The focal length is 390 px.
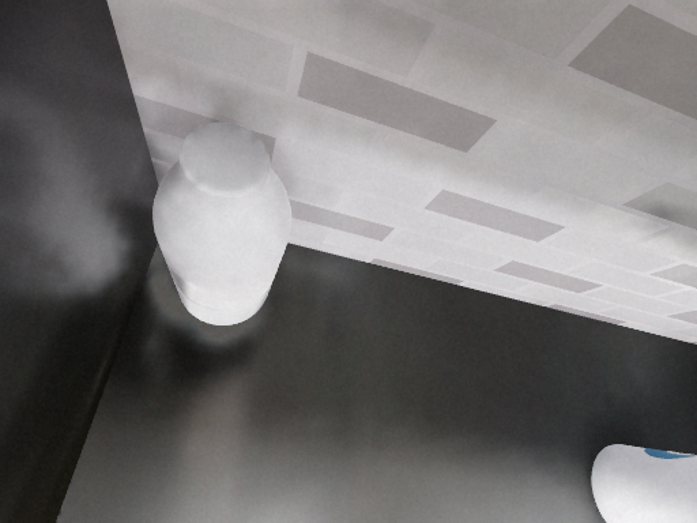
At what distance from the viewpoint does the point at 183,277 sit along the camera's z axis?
0.304 feet

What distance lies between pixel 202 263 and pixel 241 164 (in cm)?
2.4

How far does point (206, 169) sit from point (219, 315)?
0.208 ft

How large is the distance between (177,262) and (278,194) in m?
0.027

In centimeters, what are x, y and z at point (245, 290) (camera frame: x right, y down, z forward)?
(-2.7, 0.8, 10.0)

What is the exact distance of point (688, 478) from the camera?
13.0 cm

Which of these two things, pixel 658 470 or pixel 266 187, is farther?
pixel 658 470

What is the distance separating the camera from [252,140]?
73 mm

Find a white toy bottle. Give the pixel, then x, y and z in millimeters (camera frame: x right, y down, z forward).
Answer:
(221, 172), at (-23, -16, 69)

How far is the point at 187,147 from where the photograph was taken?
0.069 metres

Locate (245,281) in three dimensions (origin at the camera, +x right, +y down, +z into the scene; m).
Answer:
(-0.024, 0.005, 0.092)

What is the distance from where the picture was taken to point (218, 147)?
0.070 m

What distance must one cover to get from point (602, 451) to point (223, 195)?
0.608 feet

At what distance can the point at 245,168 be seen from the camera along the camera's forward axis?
7.1 cm

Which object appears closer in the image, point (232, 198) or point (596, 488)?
point (232, 198)

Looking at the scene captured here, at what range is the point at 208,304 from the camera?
109 millimetres

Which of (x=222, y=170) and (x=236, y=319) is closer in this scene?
(x=222, y=170)

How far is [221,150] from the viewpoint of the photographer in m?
0.070
